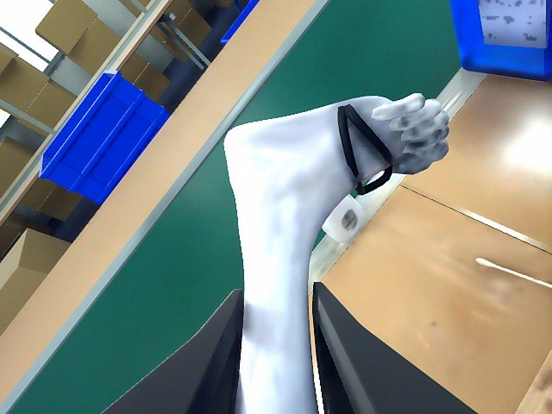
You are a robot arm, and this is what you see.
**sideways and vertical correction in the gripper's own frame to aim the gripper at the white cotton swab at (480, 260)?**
Right 18.8 cm, then down 8.5 cm.

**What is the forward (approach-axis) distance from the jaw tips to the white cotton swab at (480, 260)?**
13.8 cm.

